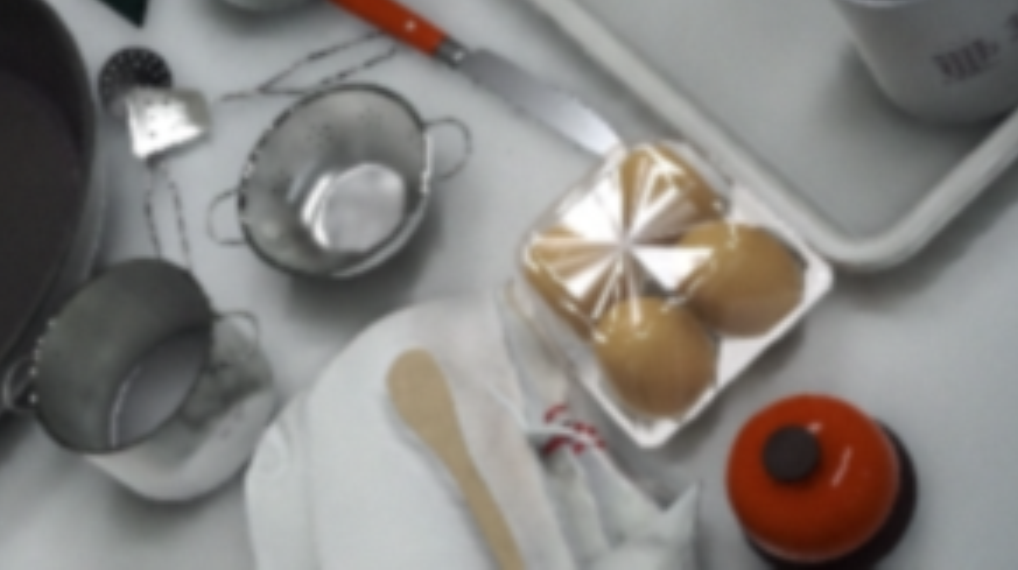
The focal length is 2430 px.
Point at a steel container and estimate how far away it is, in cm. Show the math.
Position in the image: (152, 358)
Opposite edges: (95, 464), (209, 297)
Span in the image = sqrt((209 - 95)^2 + (464 - 297)^2) = 202 px
True span: about 9.1 cm
Distance = focal length * true span / span in the image = 2430 * 9.1 / 202 = 109.5 cm
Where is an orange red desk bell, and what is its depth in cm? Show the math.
Position in the image: (792, 449)
Opposite edges: (725, 482), (915, 482)
Span in the image = 915 - 725 = 190 px
True span: about 7.2 cm
Distance = focal length * true span / span in the image = 2430 * 7.2 / 190 = 92.1 cm
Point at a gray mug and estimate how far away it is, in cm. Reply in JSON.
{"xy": [942, 50], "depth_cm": 96.2}
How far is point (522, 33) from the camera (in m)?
1.154
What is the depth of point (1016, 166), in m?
0.991
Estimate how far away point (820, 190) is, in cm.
102.4
